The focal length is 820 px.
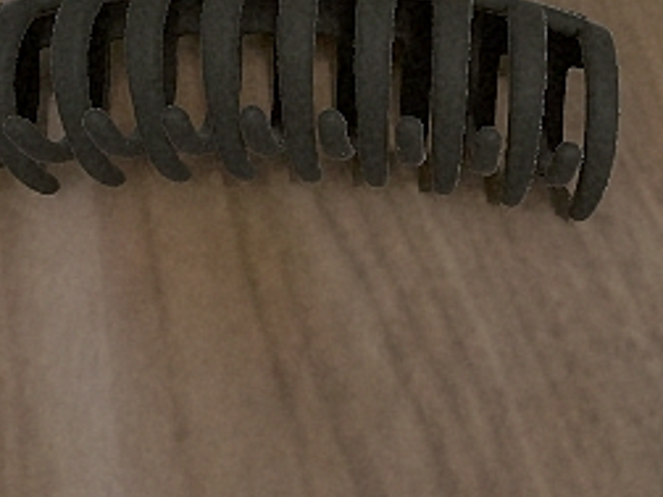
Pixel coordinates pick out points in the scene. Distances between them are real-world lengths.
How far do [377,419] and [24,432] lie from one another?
0.191 ft

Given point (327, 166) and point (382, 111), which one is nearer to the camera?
point (382, 111)

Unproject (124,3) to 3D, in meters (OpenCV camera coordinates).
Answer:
(-0.037, -0.045, 0.154)

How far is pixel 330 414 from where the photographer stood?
0.137 meters

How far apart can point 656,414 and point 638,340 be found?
0.013m

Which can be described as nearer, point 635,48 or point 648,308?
point 648,308

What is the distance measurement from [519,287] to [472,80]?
0.040 meters

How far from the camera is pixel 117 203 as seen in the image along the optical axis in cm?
15.8

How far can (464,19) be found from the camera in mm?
129

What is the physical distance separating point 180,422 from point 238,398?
10mm

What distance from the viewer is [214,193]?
0.515 ft

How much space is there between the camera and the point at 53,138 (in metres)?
0.166

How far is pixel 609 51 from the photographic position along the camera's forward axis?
0.129 meters

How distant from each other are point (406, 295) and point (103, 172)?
58 millimetres

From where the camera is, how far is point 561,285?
0.143 m

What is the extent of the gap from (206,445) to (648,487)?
0.071 meters

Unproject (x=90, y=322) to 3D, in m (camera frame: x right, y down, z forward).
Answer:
(-0.042, 0.013, 0.148)

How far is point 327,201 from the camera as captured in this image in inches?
6.07

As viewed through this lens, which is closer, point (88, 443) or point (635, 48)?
point (88, 443)

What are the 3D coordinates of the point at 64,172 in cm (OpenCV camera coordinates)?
(-5.1, -1.5, 16.2)

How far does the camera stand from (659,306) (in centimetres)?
13.9
